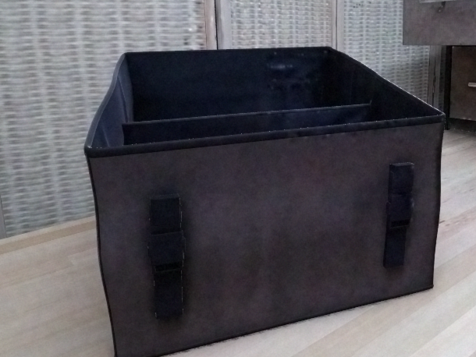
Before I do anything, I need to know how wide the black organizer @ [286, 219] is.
about 317 mm

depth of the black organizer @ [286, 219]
about 404 mm

